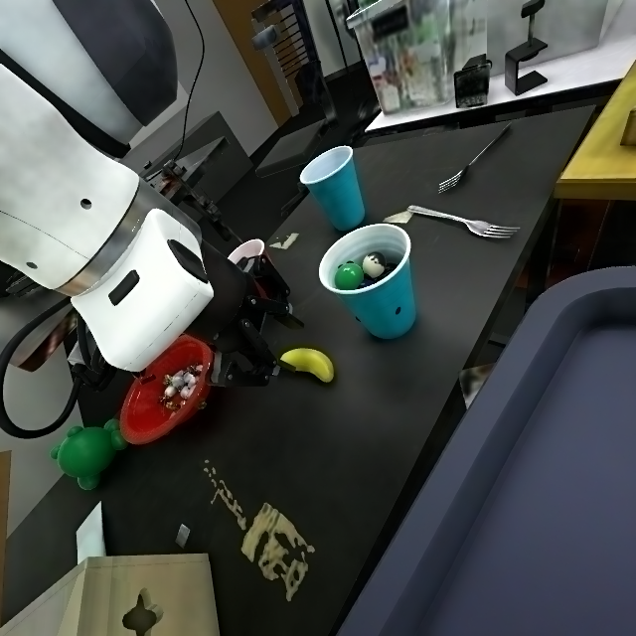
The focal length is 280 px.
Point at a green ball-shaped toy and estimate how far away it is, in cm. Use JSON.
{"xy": [343, 277], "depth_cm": 29.9}
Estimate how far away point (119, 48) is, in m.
0.162
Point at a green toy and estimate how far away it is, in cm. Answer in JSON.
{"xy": [94, 443], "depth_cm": 41.5}
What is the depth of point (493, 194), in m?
0.407
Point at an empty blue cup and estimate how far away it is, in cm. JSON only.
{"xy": [335, 183], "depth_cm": 44.4}
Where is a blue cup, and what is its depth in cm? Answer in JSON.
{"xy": [371, 312], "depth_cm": 29.2}
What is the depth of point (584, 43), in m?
0.645
